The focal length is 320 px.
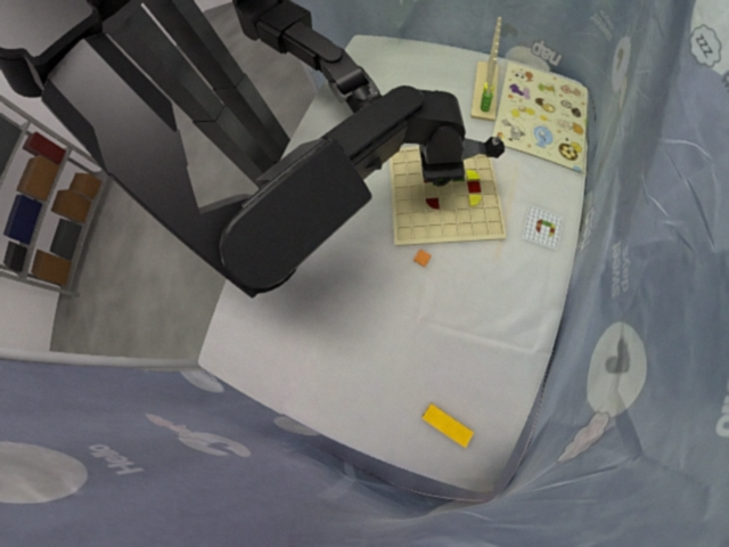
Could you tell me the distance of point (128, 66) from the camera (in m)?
0.198

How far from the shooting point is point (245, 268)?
0.287 meters

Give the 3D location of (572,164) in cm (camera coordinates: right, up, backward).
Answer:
(45.0, 23.6, -56.3)

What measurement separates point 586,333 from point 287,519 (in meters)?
0.466

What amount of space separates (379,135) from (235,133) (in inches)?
16.89

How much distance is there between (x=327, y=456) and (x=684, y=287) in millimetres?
660

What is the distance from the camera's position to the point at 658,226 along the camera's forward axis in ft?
0.829

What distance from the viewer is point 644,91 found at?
0.263 m

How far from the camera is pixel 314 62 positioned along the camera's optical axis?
1.873 feet

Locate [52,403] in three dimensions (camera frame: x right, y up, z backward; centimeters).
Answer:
(-41.2, -17.2, -25.2)

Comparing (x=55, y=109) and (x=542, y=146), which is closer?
(x=55, y=109)

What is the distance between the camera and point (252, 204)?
0.907ft

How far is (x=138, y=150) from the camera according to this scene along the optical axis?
0.727 ft

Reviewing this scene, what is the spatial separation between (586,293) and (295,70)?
2.116 metres

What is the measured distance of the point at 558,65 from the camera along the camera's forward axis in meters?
0.621

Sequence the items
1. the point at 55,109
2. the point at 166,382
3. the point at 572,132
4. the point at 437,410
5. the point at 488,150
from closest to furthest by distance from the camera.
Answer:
1. the point at 55,109
2. the point at 488,150
3. the point at 437,410
4. the point at 572,132
5. the point at 166,382

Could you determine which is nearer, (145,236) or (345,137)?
(345,137)
